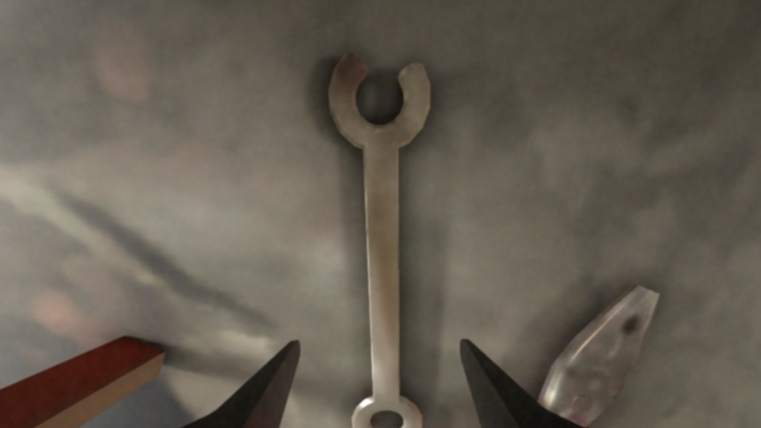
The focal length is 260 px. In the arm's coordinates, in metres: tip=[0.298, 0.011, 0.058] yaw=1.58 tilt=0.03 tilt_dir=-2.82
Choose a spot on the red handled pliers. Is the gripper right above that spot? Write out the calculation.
Red handled pliers: at (591, 360)
Where the gripper would land: (380, 289)
Error right in the image ≈ 0.094 m
Error up in the image ≈ -0.032 m
Image right, in the arm's axes = (cos(yaw), sin(yaw)) = (cos(1.58), sin(1.58)) = (-0.009, 1.000)
Image up, in the arm's axes = (-sin(yaw), cos(yaw)) = (-1.000, -0.009)
Move = error right × image right + error up × image up = 0.094 × (-0.009, 1.000) + (-0.032) × (-1.000, -0.009) = (0.031, 0.094) m
Goal = tip + move = (0.298, 0.011) + (0.031, 0.094) = (0.329, 0.105) m
Distance to move = √(0.031² + 0.094²) = 0.099 m
Lined up (within 0.02 m)? 0.099 ≥ 0.02, so no
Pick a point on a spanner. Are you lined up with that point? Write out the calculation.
Spanner: at (378, 215)
Where the gripper would land: (380, 289)
Error right in the image ≈ -0.001 m
Error up in the image ≈ 0.033 m
Image right, in the arm's axes = (cos(yaw), sin(yaw)) = (cos(1.58), sin(1.58)) = (-0.009, 1.000)
Image up, in the arm's axes = (-sin(yaw), cos(yaw)) = (-1.000, -0.009)
Move = error right × image right + error up × image up = -0.001 × (-0.009, 1.000) + 0.033 × (-1.000, -0.009) = (-0.033, -0.001) m
Goal = tip + move = (0.298, 0.011) + (-0.033, -0.001) = (0.265, 0.010) m
Distance to move = √((-0.033)² + (-0.001)²) = 0.033 m
Lined up (within 0.02 m)? 0.033 ≥ 0.02, so no
